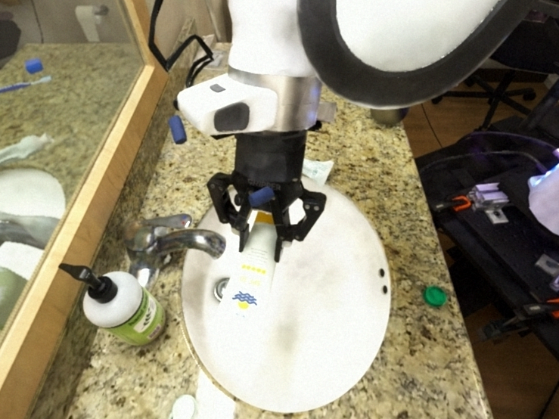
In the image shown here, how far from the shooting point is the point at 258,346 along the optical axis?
57.4 centimetres

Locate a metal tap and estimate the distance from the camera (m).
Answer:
[141, 268], 0.484 m

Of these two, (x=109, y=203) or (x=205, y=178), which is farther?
(x=205, y=178)

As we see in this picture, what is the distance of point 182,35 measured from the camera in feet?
2.645

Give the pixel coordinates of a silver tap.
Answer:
[138,234]

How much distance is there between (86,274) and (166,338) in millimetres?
190

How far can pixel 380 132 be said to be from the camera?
2.320 ft

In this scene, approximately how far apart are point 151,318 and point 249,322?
0.149m

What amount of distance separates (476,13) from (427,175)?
2.350 feet

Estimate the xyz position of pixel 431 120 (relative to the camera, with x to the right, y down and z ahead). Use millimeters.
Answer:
(963, -567, 2003)

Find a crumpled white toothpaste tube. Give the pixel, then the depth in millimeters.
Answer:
(321,169), 604 millimeters

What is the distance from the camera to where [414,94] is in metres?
0.161

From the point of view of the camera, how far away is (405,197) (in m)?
0.603

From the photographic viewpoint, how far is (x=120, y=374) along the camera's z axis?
0.419 meters

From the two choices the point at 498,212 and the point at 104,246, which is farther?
the point at 498,212

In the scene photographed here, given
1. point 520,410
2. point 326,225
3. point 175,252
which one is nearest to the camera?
point 175,252

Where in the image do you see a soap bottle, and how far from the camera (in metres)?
[140, 313], 0.376 metres

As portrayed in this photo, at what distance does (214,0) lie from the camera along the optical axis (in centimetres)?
118.5

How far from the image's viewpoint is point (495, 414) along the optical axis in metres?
1.112

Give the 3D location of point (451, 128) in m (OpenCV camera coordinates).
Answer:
(1.062, -0.506, 1.963)

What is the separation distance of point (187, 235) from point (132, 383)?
212mm
